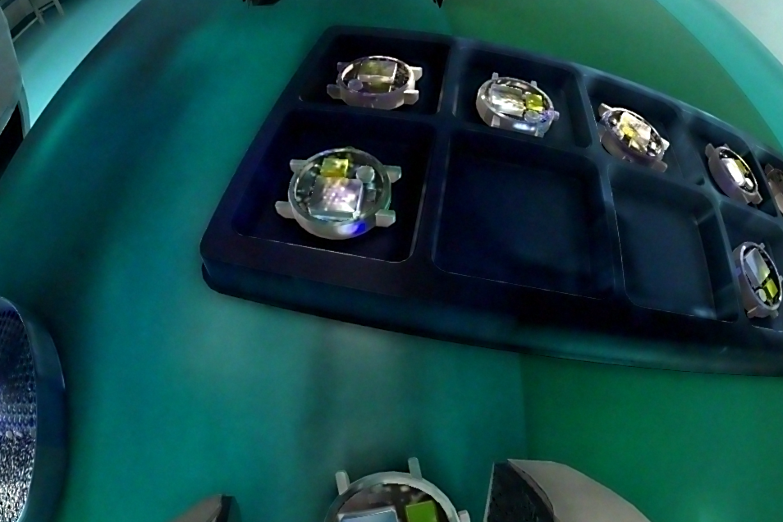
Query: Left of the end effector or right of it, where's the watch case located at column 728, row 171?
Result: Right
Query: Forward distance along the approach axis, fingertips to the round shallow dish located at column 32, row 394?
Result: 1.7 cm
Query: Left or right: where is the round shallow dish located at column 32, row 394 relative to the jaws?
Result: Left
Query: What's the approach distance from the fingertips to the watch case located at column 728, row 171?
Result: 6.6 cm
